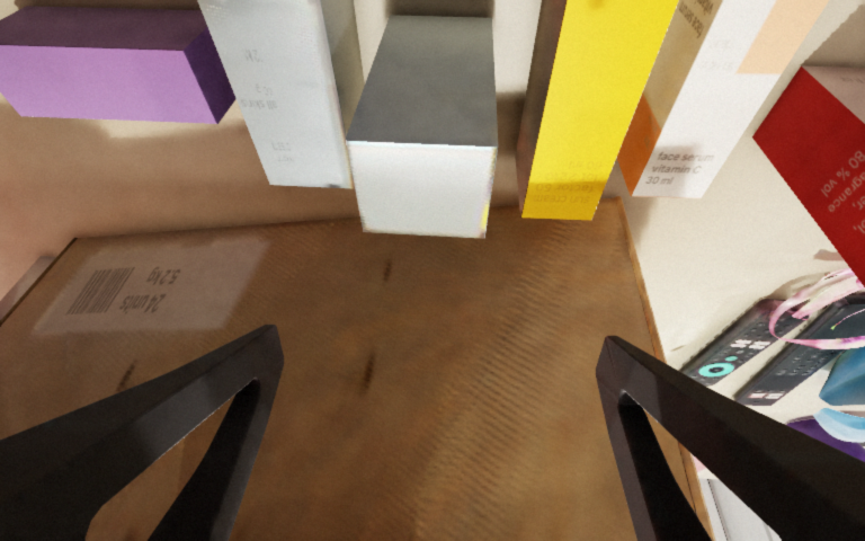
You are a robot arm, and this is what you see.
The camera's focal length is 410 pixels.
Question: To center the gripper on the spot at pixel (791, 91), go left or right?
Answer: My answer: right.

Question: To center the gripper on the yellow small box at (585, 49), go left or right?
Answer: My answer: right.

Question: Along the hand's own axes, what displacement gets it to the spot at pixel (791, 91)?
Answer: Measured from the fingertips in the gripper frame, the spot at pixel (791, 91) lies 18.7 cm to the right, 4.6 cm up and 15.9 cm forward.

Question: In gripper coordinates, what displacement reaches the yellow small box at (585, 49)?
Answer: Move 5.6 cm to the right, 6.9 cm up and 10.0 cm forward.

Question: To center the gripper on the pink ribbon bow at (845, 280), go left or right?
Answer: My answer: right.

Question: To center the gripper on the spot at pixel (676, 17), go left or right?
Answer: My answer: right.

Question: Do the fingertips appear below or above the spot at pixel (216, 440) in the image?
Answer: The fingertips appear above the spot at pixel (216, 440) in the image.

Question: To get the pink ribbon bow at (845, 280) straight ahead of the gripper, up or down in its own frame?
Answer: In the gripper frame, the vertical direction toward the pink ribbon bow at (845, 280) is down.

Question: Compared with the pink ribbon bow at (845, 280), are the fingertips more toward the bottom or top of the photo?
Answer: The fingertips are nearer the bottom of the photo than the pink ribbon bow at (845, 280).

